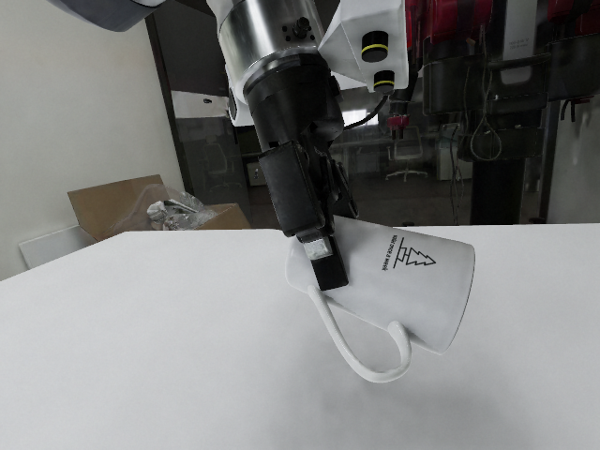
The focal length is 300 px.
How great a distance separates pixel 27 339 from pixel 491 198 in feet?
5.143

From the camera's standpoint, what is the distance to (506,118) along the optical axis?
1.215m

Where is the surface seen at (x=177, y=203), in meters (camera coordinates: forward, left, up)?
(1.908, 0.770, 0.133)

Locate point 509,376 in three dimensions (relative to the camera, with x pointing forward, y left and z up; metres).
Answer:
(0.257, -0.178, -0.128)

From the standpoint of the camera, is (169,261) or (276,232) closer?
(169,261)

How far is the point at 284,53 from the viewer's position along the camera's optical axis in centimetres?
22.2

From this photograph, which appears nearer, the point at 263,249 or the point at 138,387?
the point at 138,387

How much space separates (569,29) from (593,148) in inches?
23.84

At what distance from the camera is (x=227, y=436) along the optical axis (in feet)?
0.767

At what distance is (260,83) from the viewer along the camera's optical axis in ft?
0.758

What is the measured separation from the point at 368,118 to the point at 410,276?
21.0 centimetres

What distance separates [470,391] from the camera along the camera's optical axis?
0.247 m

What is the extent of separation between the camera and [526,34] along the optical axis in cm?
110.7

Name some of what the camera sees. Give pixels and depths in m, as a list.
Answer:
- white cup [388,295]: 0.205 m

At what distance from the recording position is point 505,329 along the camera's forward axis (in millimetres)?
312

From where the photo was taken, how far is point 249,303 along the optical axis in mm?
422

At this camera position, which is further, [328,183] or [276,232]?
[276,232]

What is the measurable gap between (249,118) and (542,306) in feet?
1.260
